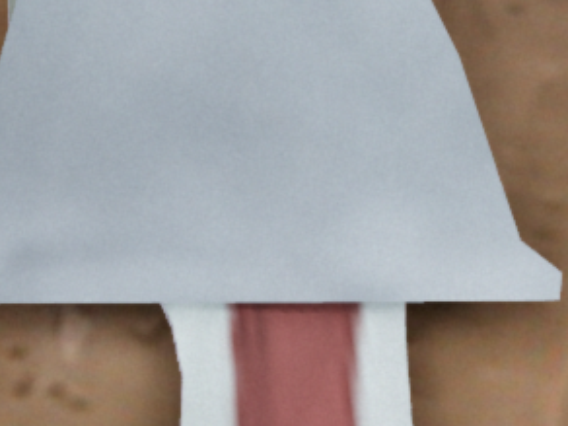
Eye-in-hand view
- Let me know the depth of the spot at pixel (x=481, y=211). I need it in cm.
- 19.3 cm
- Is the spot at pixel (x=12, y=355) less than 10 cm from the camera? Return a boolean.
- False
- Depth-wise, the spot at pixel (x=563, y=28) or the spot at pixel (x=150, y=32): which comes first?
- The spot at pixel (x=150, y=32)
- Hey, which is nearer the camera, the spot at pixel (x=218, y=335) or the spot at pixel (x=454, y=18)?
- The spot at pixel (x=218, y=335)
